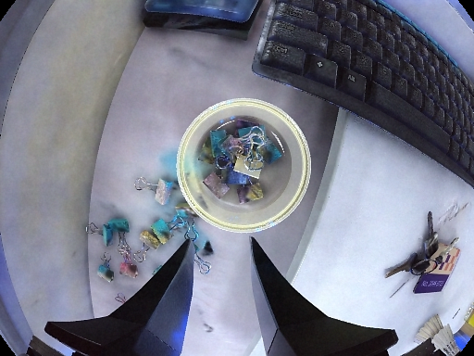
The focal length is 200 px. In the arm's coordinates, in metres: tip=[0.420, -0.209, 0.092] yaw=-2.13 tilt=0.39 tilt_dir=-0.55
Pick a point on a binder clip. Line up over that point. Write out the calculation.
Binder clip: at (217, 151)
Going straight down, the gripper lands at: (225, 224)
Error right in the image ≈ -0.006 m
Error up in the image ≈ 0.055 m
Image right, in the arm's axes = (cos(yaw), sin(yaw)) = (cos(-2.13), sin(-2.13)) = (-0.531, -0.848)
Image up, in the arm's axes = (-sin(yaw), cos(yaw)) = (0.848, -0.531)
Move = error right · image right + error up · image up = -0.006 · (-0.531, -0.848) + 0.055 · (0.848, -0.531) = (0.050, -0.024) m
Target = tip + move = (0.420, -0.209) + (0.050, -0.024) = (0.470, -0.233) m
Distance to move = √(0.050² + (-0.024)²) = 0.055 m
Already lined up (within 0.02 m)? 0.055 ≥ 0.02, so no
